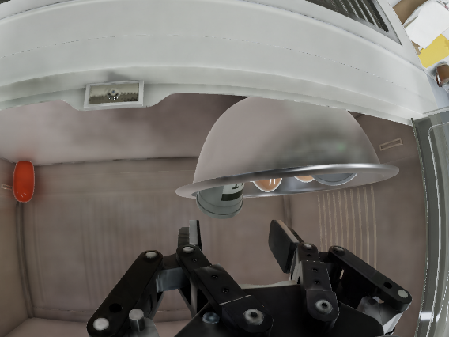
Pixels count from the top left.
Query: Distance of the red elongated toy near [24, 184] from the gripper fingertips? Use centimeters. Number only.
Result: 30.5
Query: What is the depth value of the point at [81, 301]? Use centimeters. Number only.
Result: 30.8
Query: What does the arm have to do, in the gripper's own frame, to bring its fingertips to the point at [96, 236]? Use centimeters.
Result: 17.2 to the left, 8.4 down, 15.6 forward
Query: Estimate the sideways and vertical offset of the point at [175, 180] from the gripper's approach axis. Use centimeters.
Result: 4.9 to the left, 1.2 down
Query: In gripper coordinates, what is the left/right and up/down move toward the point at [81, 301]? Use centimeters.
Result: 20.8 to the left, 18.1 down
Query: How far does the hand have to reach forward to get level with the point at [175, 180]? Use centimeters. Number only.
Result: 20.0
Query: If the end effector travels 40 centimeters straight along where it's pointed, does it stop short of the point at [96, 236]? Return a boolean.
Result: false
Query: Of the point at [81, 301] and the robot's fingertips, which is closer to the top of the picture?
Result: the robot's fingertips
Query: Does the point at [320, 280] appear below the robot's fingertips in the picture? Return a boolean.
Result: true
